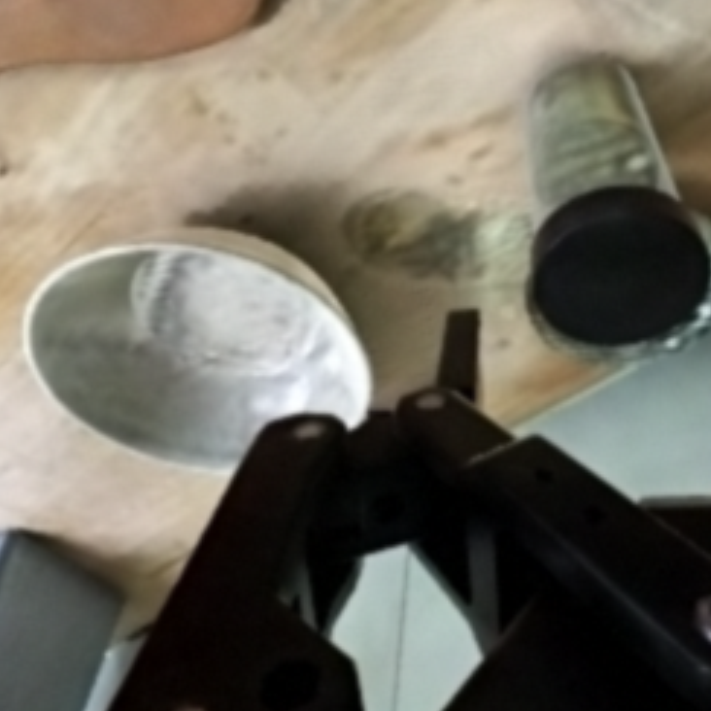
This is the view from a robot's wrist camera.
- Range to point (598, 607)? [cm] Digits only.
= 7.5
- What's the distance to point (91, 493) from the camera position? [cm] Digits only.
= 50.5
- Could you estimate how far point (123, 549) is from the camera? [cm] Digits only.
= 55.4
